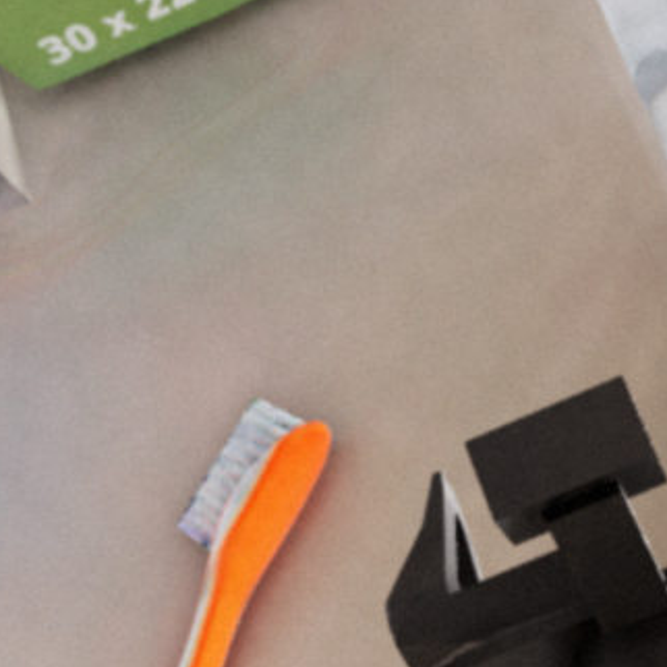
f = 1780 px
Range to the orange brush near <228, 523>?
The camera is 828 mm from the orange brush near <228, 523>.
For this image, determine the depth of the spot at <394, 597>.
507 mm.
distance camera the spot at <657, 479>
About 436 mm.
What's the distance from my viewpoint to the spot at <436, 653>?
Looks like 496 mm.
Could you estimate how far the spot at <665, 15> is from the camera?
1029 mm or so.
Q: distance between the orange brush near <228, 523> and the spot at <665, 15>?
It comes to 416 mm.
